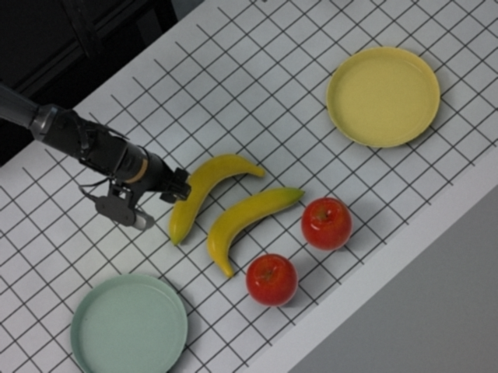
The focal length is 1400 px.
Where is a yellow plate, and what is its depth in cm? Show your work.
Pixel: (366, 87)
Edges: (345, 135), (421, 59)
Size in pixels = √((421 − 345)² + (135 − 59)²) = 107 px
True size ≈ 18.0 cm
Depth = focal length × true size ÷ size in pixels = 1400 × 18.0 ÷ 107 = 235.5 cm
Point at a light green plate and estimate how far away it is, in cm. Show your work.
Pixel: (117, 342)
Edges: (71, 323), (187, 323)
Size in pixels = 187 − 71 = 116 px
True size ≈ 18.4 cm
Depth = focal length × true size ÷ size in pixels = 1400 × 18.4 ÷ 116 = 222.1 cm
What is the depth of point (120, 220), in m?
2.089
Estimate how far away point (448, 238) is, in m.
1.364
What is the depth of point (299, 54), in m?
2.360
